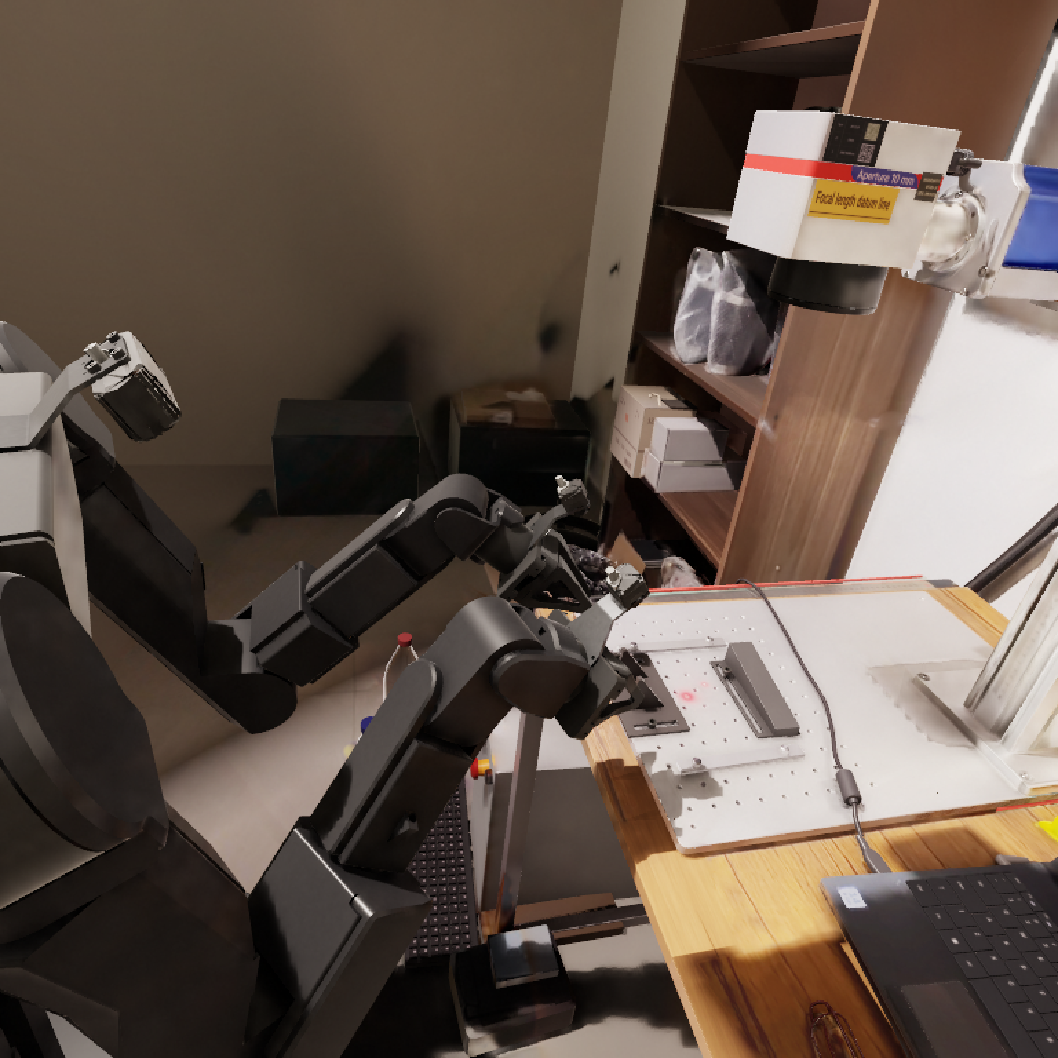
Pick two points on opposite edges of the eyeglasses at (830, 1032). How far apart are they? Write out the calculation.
True size ≈ 2.8 cm
Edges: (813, 1042), (848, 1024)
Apparent size = √((848 − 813)² + (1042 − 1024)²) = 39 px
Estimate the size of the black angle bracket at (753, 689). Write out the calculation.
True size ≈ 12.3 cm
Edges: (727, 647), (783, 737)
Apparent size = √((783 − 727)² + (737 − 647)²) = 106 px
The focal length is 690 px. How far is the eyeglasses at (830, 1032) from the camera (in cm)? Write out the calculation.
Depth = focal length × true size / apparent size = 690 × 2.8 / 39 = 49.5 cm
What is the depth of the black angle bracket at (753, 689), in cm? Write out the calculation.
Depth = focal length × true size / apparent size = 690 × 12.3 / 106 = 80.1 cm
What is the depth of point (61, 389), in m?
0.40
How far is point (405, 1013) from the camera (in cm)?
118.3
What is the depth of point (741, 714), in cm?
76.7
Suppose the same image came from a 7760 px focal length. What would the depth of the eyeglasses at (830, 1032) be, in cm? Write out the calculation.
Depth = focal length × true size / apparent size = 7760 × 2.8 / 39 = 557.1 cm
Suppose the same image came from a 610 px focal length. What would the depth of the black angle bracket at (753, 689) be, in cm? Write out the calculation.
Depth = focal length × true size / apparent size = 610 × 12.3 / 106 = 70.8 cm
